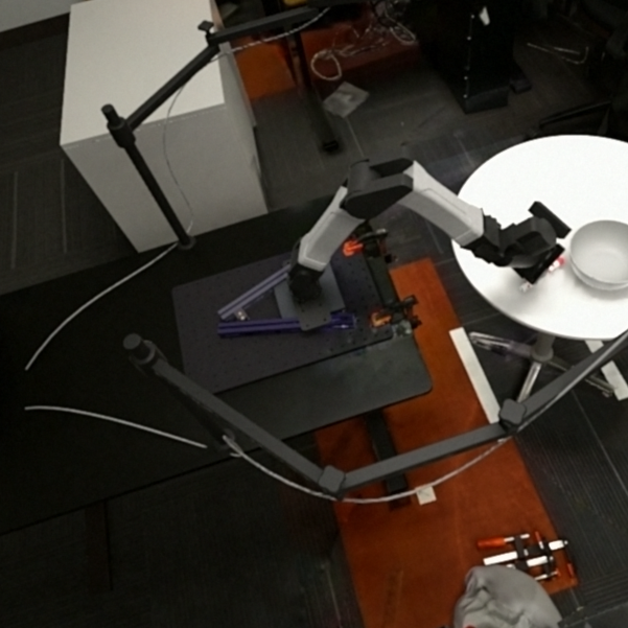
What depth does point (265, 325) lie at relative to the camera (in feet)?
4.299

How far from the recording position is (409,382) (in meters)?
1.211

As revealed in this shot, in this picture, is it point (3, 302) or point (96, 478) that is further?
point (3, 302)

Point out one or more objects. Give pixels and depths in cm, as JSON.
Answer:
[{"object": "gray bowl", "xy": [615, 260], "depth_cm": 127.3}]

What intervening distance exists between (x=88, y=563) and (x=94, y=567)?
0.085 ft

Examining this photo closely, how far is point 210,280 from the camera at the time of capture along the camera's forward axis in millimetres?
1423

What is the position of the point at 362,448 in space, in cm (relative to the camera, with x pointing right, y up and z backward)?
(16.0, -44.2, -192.1)

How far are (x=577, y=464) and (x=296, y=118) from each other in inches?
77.31

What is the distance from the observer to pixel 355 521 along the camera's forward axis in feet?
5.922

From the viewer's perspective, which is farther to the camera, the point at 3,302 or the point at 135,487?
the point at 3,302

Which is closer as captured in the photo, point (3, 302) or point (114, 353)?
point (114, 353)

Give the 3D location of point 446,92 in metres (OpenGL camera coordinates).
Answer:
(0.627, 1.043, -2.732)

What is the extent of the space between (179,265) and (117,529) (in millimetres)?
976

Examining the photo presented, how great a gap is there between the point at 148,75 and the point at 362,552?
162.5cm

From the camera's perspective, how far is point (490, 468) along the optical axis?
1808mm

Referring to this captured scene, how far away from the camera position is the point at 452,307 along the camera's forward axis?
83.86 inches

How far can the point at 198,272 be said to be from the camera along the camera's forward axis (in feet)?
4.787

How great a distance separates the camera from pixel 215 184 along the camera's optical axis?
6.713 feet
